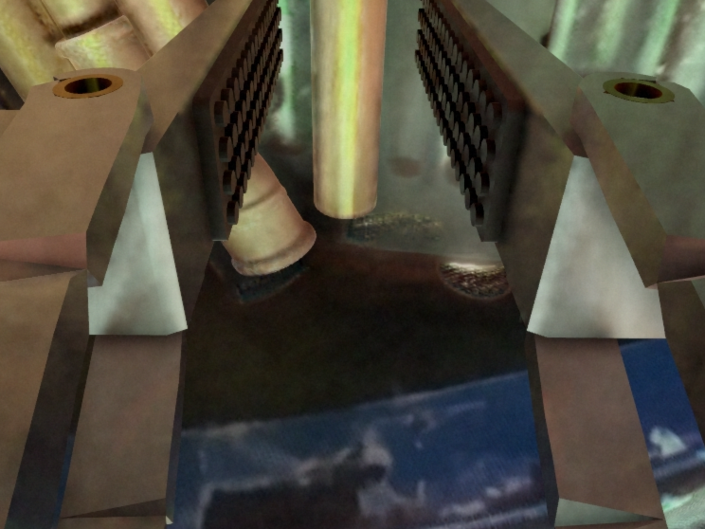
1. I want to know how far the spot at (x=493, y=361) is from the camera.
17.9 cm
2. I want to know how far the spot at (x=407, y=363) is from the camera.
17.5 cm
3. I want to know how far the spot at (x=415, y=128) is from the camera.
16.3 cm
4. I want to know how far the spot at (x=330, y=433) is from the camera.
15.6 cm
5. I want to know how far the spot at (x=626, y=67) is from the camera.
15.0 cm
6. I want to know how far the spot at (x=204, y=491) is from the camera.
13.6 cm
